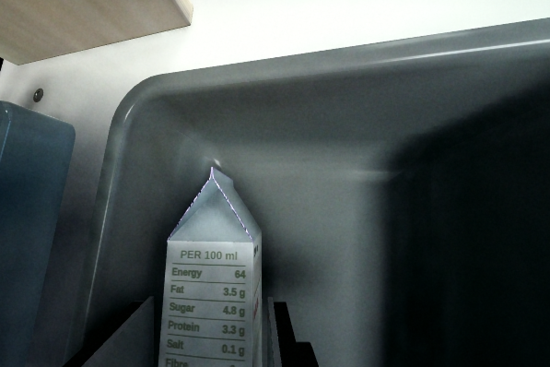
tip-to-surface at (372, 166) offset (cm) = right by 7.9, up by 7.2, forward by 1.6
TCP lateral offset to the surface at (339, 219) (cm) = right by 6.4
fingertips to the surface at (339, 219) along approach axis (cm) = 2.0
